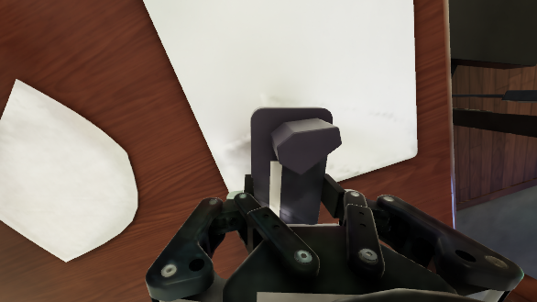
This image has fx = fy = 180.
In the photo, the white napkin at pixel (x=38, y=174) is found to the left of the gripper.
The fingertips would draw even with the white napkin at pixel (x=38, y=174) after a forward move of 3.6 centimeters.
